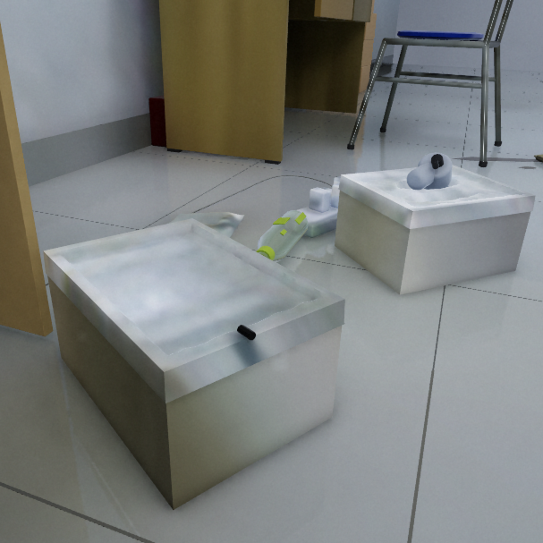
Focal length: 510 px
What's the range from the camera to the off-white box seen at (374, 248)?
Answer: 88.0cm
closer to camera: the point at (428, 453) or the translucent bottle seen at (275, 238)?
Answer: The point at (428, 453)
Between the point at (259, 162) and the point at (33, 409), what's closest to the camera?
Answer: The point at (33, 409)
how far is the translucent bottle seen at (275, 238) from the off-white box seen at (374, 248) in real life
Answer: 17.0cm
